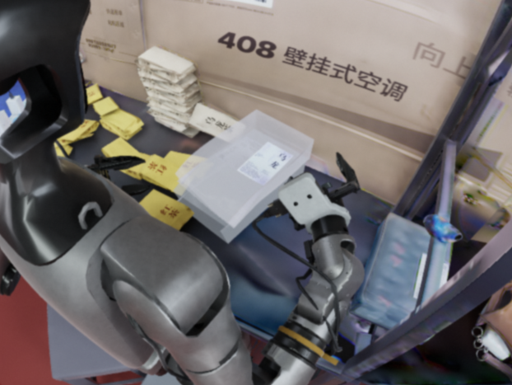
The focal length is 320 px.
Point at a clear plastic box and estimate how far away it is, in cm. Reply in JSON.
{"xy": [216, 178], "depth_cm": 54.5}
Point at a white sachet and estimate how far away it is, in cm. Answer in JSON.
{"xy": [169, 62], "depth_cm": 63.9}
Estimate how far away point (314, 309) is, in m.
0.363
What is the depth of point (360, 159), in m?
0.684
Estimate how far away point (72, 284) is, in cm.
20.0
